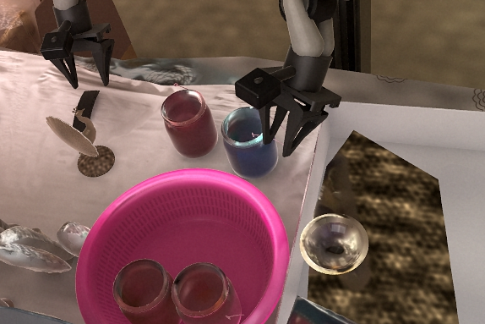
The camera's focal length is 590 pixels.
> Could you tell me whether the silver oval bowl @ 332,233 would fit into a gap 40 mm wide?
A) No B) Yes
A
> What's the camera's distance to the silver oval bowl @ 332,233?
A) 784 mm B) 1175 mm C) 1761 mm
A
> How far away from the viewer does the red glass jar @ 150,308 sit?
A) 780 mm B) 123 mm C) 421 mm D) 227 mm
A
